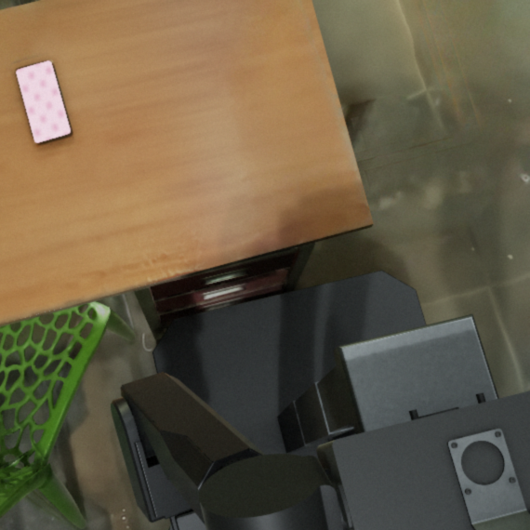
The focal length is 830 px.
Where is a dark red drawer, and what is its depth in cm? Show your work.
Location: (218, 290)
Edges: (157, 307), (286, 275)
Size in pixels = √((286 - 157)² + (307 - 275)²) = 133 px
Physical size ≈ 27.9 cm
Distance = focal length × physical size / size in pixels = 830 × 27.9 / 133 = 174.1 cm
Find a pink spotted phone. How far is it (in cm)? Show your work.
Location: (46, 116)
Edges: (24, 108), (63, 97)
Size in pixels = √((63 - 24)² + (108 - 97)²) = 41 px
Physical size ≈ 6.9 cm
Distance = focal length × physical size / size in pixels = 830 × 6.9 / 41 = 139.7 cm
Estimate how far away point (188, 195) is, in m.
1.425
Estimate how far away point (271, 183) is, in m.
1.433
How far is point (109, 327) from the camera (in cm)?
175.1
